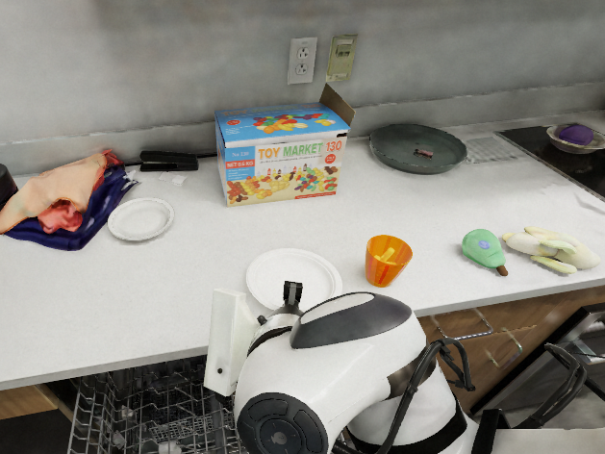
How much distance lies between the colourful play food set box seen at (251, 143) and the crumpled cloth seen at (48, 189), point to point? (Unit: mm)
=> 467
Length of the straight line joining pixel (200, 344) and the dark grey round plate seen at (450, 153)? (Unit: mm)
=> 910
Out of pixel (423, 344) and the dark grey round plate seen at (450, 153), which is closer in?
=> pixel (423, 344)
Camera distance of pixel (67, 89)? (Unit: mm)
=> 776
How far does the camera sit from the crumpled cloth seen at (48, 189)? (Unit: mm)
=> 678
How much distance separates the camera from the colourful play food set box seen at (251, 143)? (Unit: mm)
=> 745
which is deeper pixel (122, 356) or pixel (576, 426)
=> pixel (576, 426)
